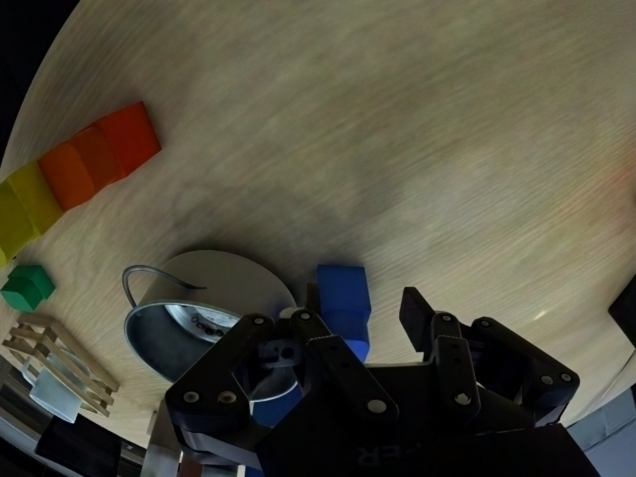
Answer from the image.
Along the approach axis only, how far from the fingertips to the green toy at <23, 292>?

0.8 centimeters

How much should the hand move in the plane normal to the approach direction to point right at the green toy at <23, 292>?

30.5 centimeters left, 1.8 centimeters down

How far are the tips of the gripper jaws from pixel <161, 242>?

13.7 centimeters

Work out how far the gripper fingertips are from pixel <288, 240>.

5.6 centimeters

